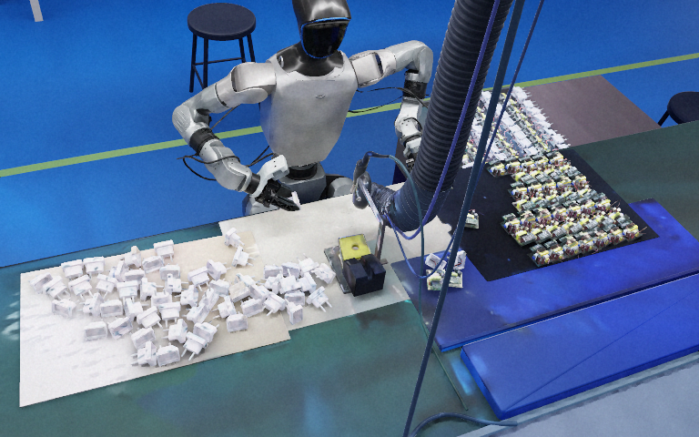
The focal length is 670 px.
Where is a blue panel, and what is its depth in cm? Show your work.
Location: (589, 348)
Edge pixels: (578, 310), (601, 385)
Span in pixels = √((601 − 578)² + (385 − 310)²) = 78 px
True span ≈ 17.7 cm
Distance = focal length × true span ÷ span in pixels = 670 × 17.7 ÷ 78 = 152.0 cm
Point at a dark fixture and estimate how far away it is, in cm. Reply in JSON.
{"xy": [357, 279], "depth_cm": 146.3}
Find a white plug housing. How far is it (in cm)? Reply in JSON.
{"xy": [144, 338], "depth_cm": 137.3}
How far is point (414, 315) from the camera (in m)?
1.484
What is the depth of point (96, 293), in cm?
141.7
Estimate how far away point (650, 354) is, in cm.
142.2
